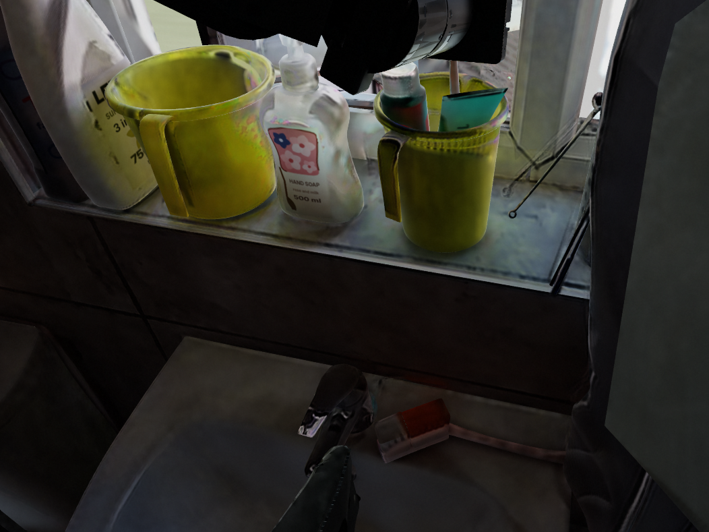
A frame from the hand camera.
Input: Could you tell me how far to the left or right the brush at pixel (404, 435) is from the fingers? Report lengths in cm. Number only. Count left as positive.
Output: +5.5
Input: how far do I still have to push forward to be even with the white soap bottle at pixel (326, 177)
Report lengths in cm. Number only.
Output: 38.8
Input: Can you see if the white soap bottle at pixel (326, 177) is left of the fingertips?
Output: yep
Input: Operator question: is the chrome tap at pixel (352, 399) on the right of the gripper?
Output: nope
